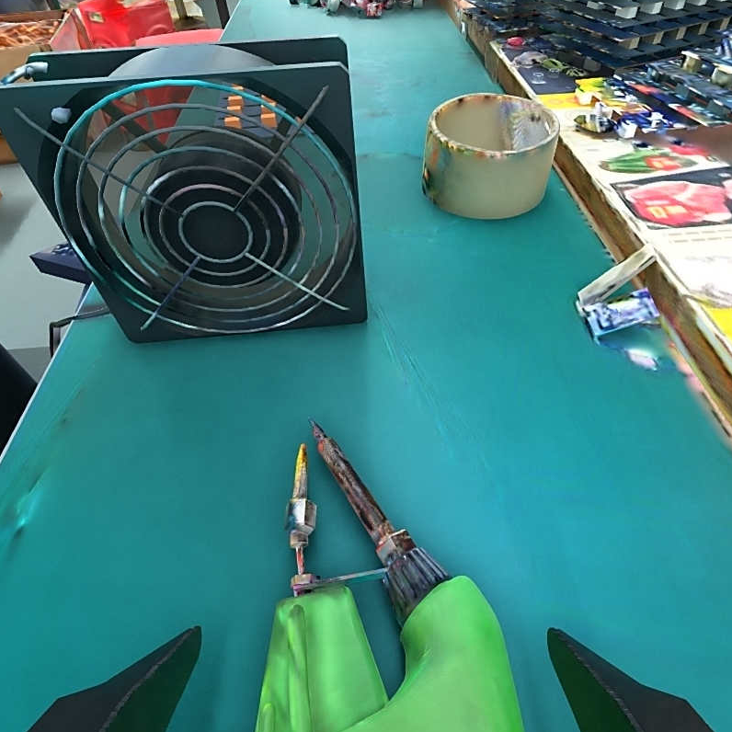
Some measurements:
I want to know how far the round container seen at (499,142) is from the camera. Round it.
Roughly 33 centimeters
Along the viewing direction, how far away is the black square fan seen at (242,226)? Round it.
Roughly 19 centimeters
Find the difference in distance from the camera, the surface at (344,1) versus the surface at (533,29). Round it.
Roughly 17 centimeters
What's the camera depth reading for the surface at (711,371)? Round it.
Roughly 20 centimeters
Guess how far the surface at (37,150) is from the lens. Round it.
Roughly 16 centimeters
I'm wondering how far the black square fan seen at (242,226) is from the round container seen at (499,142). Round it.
Roughly 23 centimeters
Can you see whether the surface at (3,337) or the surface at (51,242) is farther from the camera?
The surface at (51,242)
